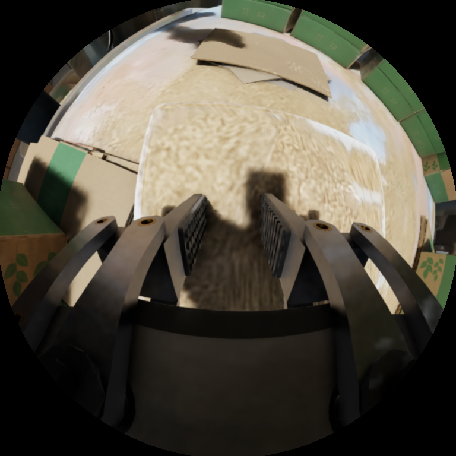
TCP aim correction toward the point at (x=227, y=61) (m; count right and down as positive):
(-0.009, -0.200)
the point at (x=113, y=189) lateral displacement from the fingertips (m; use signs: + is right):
-0.112
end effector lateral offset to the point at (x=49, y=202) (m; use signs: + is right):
-0.232
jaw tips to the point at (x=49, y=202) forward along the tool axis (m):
0.005
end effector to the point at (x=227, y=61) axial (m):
0.141
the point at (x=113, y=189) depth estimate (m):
0.119
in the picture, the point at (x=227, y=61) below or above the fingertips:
above
